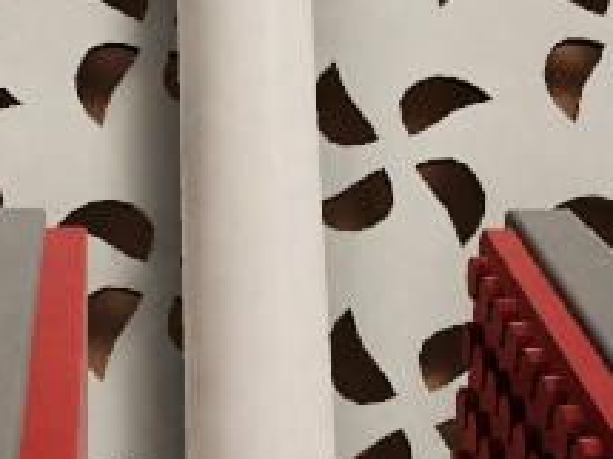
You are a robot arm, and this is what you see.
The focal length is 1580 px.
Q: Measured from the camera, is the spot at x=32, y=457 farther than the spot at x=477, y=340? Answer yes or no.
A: no
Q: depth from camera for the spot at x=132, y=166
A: 14.5 centimetres
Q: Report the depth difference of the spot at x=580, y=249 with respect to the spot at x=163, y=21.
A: -4.1 centimetres
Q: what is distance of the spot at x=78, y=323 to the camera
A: 9.5 centimetres
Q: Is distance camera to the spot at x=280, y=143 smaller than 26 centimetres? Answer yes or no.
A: yes
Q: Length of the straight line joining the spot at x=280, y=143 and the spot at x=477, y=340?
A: 2.9 centimetres
